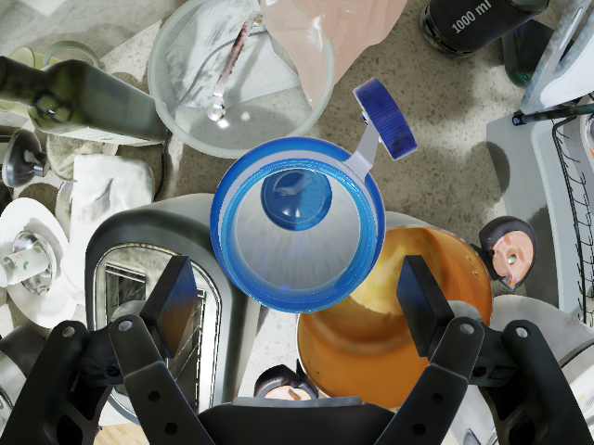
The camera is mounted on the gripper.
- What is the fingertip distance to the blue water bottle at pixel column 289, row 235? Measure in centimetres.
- about 23.1 cm
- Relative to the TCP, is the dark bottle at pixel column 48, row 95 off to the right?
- no
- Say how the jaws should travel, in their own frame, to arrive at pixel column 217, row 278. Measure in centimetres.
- 5.8 cm left, 6.0 cm down, 6.3 cm forward
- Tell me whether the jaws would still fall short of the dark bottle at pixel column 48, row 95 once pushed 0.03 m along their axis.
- yes
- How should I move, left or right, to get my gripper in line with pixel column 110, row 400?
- left
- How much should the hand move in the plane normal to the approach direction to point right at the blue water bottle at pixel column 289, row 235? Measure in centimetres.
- 0.9 cm left, 10.4 cm down
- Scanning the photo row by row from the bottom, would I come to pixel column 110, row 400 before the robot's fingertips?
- yes
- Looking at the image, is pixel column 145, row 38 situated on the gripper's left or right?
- left
